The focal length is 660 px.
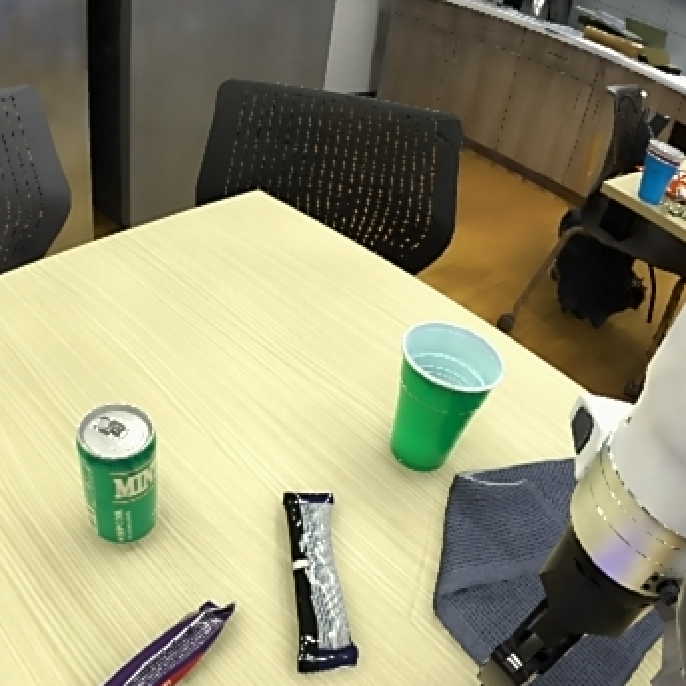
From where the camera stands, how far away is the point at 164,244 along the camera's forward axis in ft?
2.783

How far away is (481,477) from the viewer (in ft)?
1.975

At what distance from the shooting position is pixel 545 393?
0.738m

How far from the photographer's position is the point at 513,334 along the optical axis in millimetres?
2165

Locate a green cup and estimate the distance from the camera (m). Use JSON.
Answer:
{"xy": [449, 399], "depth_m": 0.530}

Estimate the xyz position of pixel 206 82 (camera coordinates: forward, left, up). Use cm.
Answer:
(201.0, 41.1, 85.6)

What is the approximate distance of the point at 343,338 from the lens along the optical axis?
2.445 ft

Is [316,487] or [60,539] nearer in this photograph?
[60,539]

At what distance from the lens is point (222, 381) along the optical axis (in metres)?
0.649

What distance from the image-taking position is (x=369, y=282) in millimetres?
855

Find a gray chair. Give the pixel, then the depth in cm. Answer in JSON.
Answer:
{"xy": [48, 222], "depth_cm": 106.2}

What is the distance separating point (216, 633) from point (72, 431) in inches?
9.79

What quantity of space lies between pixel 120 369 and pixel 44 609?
278 mm

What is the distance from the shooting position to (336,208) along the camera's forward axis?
3.922 ft

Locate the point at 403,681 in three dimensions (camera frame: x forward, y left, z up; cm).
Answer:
(43.0, -5.1, -23.9)

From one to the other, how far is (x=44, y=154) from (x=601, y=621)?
3.441 ft

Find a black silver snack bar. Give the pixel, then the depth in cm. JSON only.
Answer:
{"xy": [326, 617], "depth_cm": 43.6}

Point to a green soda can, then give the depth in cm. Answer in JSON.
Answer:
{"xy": [108, 475], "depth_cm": 41.8}

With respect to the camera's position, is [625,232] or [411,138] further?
[625,232]

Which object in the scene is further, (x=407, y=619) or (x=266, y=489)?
(x=266, y=489)

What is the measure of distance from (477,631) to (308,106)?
91.0 cm
